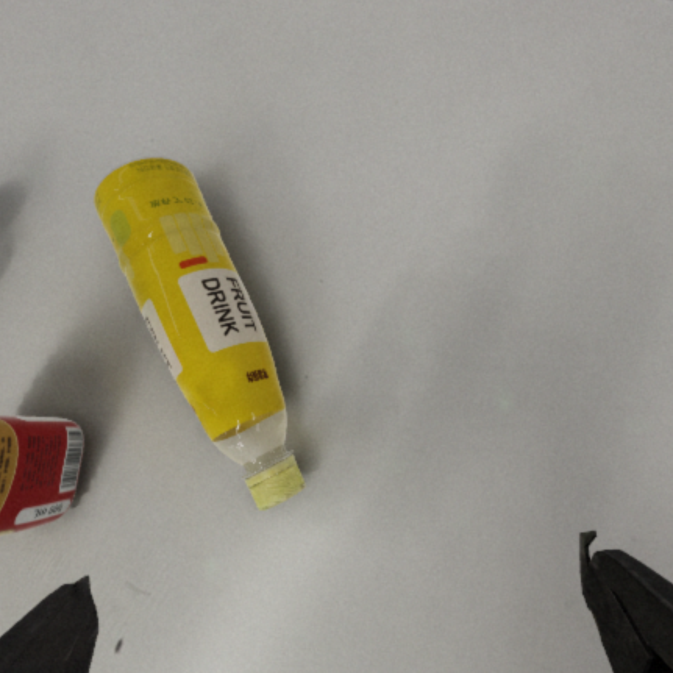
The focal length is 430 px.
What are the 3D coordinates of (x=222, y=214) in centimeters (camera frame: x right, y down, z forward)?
(-8.6, -9.1, 31.7)

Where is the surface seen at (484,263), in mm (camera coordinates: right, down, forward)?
(100, -50, 297)

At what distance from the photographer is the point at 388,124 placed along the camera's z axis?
0.33 meters

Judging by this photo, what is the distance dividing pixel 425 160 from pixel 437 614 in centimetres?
29.3

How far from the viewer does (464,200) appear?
1.009 feet

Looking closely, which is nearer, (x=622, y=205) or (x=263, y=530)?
(x=263, y=530)

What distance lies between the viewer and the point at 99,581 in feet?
0.87

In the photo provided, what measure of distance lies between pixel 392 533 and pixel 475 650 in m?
0.07

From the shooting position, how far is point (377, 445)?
27.4cm

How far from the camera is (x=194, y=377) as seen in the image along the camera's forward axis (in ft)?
0.77

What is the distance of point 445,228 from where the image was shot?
0.996 ft

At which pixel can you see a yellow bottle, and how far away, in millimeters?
[210,322], 236 millimeters

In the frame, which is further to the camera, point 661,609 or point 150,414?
point 150,414

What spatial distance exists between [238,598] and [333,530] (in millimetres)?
69

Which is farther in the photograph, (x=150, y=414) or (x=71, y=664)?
(x=150, y=414)

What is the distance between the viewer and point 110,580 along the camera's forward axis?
10.47 inches

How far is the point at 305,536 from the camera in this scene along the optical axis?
26.5 cm

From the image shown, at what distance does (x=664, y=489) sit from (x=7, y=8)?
25.33 inches
